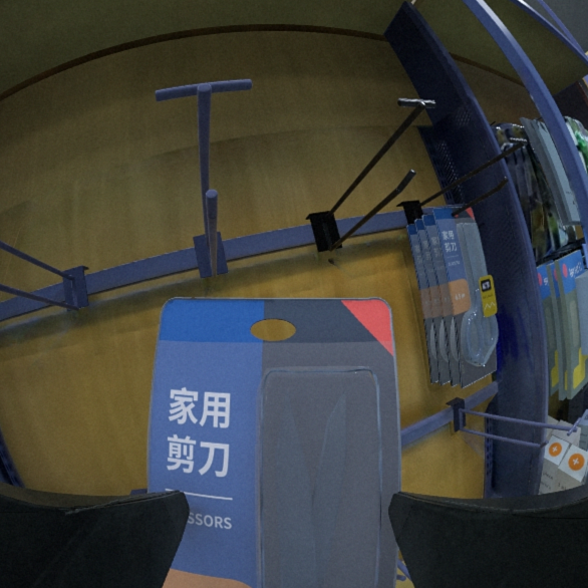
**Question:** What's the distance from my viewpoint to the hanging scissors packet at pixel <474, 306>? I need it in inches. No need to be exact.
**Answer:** 13 inches

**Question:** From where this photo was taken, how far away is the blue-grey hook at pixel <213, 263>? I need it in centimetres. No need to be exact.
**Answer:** 27 centimetres

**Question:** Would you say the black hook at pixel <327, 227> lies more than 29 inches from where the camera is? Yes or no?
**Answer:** no

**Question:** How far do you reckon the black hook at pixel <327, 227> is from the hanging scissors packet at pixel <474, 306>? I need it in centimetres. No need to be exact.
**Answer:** 23 centimetres

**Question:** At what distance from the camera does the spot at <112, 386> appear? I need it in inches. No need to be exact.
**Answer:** 14 inches

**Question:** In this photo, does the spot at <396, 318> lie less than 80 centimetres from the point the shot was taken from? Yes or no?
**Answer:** yes

